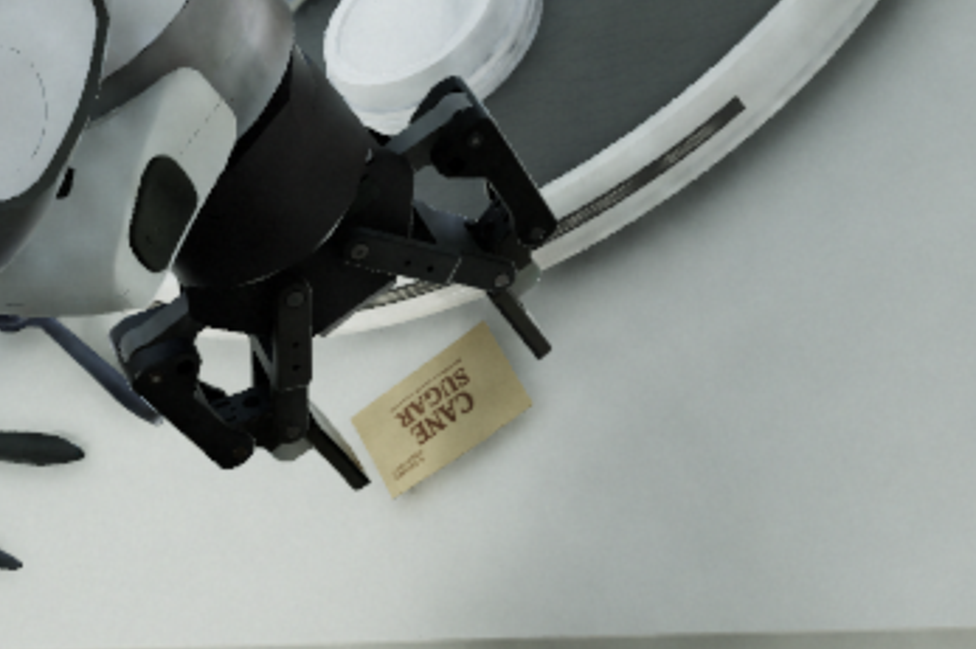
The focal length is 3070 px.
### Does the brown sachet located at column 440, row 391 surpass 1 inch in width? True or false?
true

